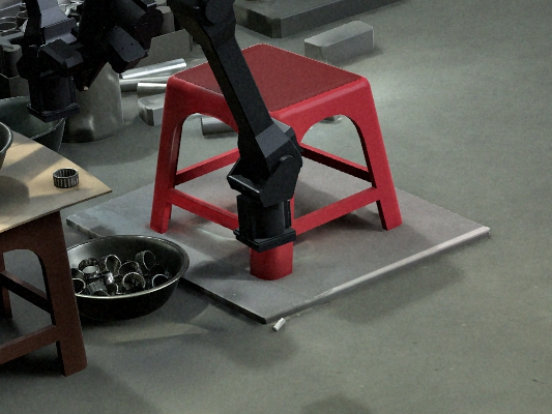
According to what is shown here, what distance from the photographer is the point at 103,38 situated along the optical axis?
3186 mm

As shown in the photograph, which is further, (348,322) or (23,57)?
(23,57)

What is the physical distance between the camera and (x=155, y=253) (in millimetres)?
3241

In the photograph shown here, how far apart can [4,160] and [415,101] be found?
106.2 cm

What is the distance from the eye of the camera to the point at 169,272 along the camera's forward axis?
3201 mm

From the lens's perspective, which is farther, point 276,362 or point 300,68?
point 300,68

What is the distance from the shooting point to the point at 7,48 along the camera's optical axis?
155.43 inches

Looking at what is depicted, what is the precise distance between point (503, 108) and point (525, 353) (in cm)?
91.5

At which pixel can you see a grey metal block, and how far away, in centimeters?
(340, 46), 404.2 centimeters

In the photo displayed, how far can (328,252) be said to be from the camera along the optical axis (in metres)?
3.27

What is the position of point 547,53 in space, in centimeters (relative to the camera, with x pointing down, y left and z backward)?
(-29.1, -51.3, -403.2)

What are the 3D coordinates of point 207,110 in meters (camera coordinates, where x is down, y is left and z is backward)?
(-0.147, 0.104, -3.230)

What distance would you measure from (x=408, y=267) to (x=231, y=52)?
0.61m

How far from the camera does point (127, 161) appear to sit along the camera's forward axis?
3.68 metres

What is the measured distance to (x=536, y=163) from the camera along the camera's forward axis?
356.4 centimetres

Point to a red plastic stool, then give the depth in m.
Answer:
(302, 99), 3.171 m

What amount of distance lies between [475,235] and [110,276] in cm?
57.3

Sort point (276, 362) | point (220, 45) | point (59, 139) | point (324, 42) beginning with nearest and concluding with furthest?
point (220, 45), point (276, 362), point (59, 139), point (324, 42)

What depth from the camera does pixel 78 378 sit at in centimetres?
297.9
